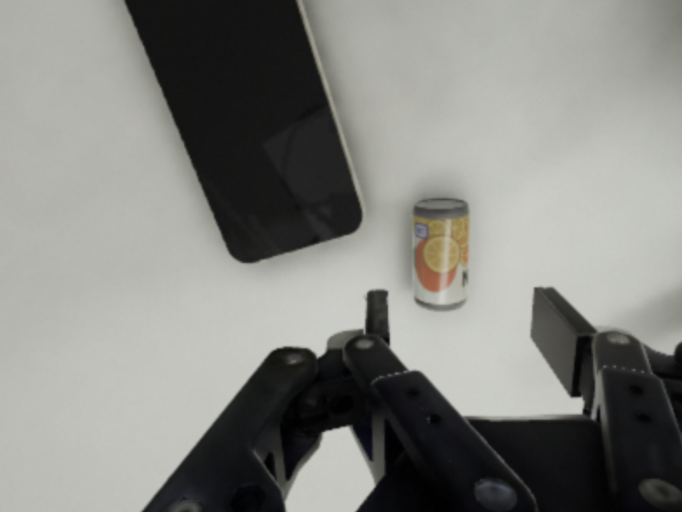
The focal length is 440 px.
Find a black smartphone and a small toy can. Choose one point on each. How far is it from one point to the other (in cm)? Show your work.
Black smartphone: at (213, 74), depth ~ 19.4 cm
Small toy can: at (449, 248), depth ~ 20.4 cm
Gap in the image plane ~ 13.2 cm
Depth gap = 20.4 - 19.4 = 1.0 cm
Distance = sqrt(gap in the image plane**2 + depth gap**2) = sqrt(13.2**2 + 1.0**2) = 13.2 cm
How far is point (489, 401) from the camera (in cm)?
26.0
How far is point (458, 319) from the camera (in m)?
0.24
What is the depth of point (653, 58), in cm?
20.4
